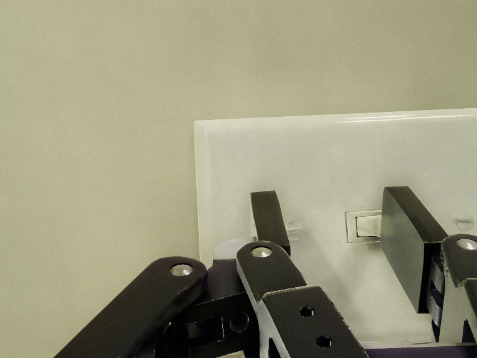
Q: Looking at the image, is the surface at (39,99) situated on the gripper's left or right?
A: left
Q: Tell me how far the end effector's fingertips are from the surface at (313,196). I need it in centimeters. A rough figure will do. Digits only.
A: 2
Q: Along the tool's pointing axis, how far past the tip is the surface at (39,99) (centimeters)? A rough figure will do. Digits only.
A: 4
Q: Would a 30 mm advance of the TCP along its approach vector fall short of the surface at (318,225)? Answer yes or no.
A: No
